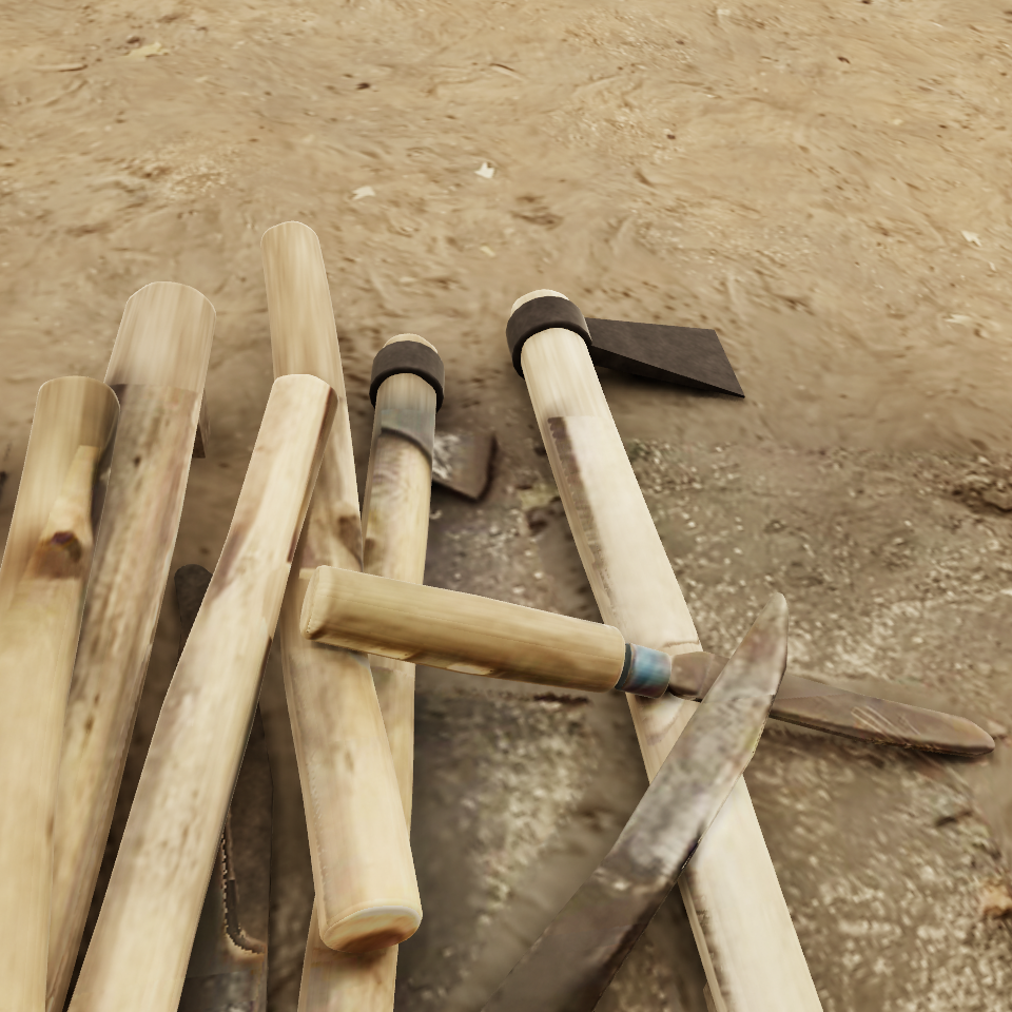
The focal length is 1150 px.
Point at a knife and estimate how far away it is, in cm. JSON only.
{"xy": [578, 657], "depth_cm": 52.0}
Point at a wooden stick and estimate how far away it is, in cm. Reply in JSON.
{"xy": [199, 728], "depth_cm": 46.1}
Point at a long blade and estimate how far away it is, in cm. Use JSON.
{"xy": [670, 840], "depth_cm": 49.7}
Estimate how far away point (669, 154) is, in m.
1.02
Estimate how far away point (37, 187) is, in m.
0.87
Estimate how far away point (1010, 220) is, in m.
1.01
